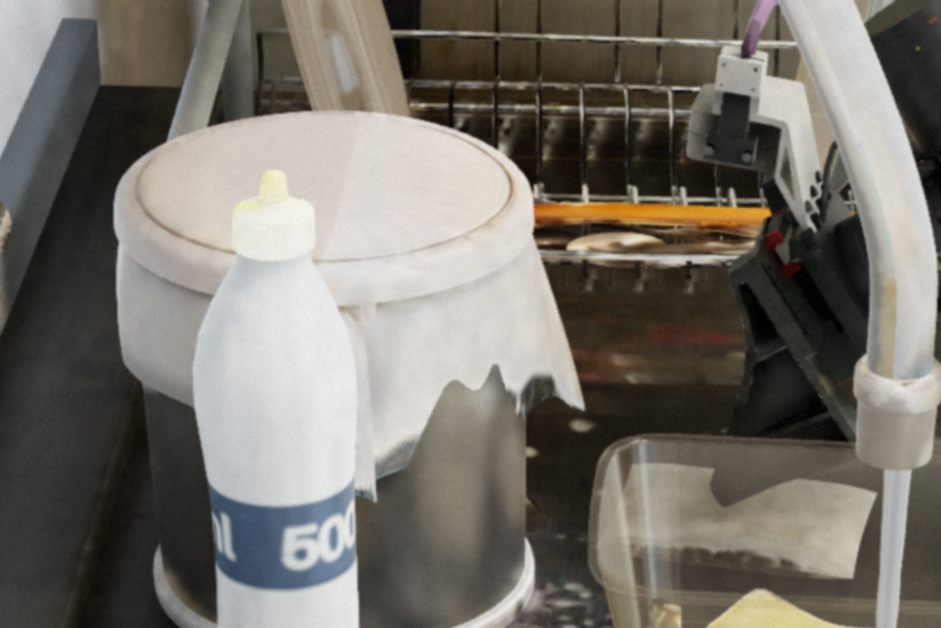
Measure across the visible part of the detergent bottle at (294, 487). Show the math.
Physical span ~ 5.6 cm
Opposite edges: (208, 492), (354, 484)
Span in pixels = sqrt((354 - 208)**2 + (492 - 484)**2) = 146 px
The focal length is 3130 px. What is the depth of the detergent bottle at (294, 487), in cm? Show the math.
Depth = focal length * physical span / span in pixels = 3130 * 5.6 / 146 = 120.1 cm
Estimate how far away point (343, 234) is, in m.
1.281
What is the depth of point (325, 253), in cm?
126.8
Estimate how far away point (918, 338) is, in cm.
96.1
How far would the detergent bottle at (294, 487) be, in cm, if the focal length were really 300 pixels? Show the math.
Depth = focal length * physical span / span in pixels = 300 * 5.6 / 146 = 11.5 cm
